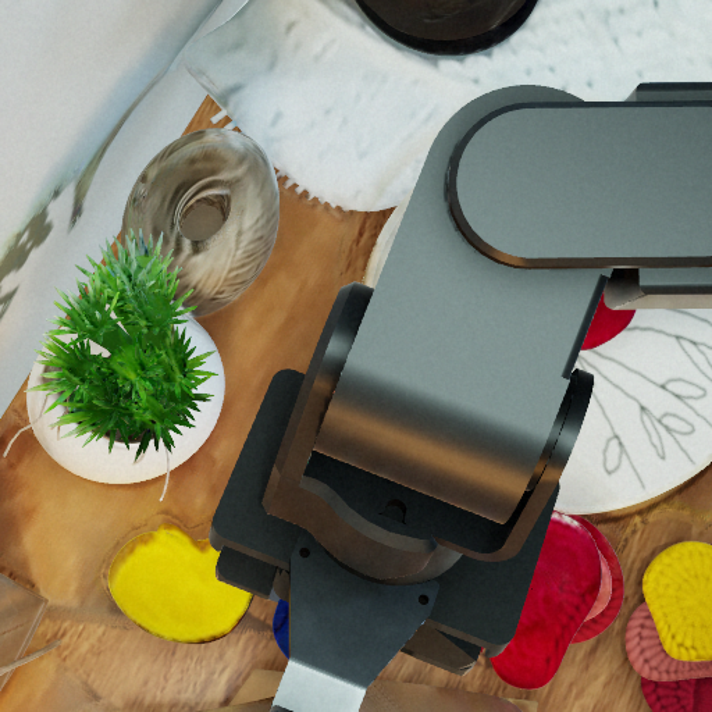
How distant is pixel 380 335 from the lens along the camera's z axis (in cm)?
44.6

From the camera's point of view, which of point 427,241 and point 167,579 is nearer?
point 427,241

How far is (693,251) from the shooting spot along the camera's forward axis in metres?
0.43

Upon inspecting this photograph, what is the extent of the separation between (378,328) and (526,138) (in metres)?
0.06

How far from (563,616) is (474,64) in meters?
0.22

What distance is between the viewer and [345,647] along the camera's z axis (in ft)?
1.69

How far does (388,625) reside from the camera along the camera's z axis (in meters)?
0.52

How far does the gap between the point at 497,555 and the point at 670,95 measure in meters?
0.14

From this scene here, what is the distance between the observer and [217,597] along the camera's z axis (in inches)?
24.38

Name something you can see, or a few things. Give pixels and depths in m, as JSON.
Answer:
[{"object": "small green potted plant", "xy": [110, 383], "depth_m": 0.553}]

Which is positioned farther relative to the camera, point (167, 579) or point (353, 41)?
point (353, 41)

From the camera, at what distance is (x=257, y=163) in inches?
24.63

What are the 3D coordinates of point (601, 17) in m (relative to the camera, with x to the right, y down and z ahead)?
(0.100, -0.138, 0.686)

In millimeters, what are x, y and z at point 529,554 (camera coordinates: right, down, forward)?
(56, 64, 544)

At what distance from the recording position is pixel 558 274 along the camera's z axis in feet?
1.47

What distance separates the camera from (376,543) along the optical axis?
0.49 meters

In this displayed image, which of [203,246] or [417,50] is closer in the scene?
[203,246]

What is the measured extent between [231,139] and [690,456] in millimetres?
212
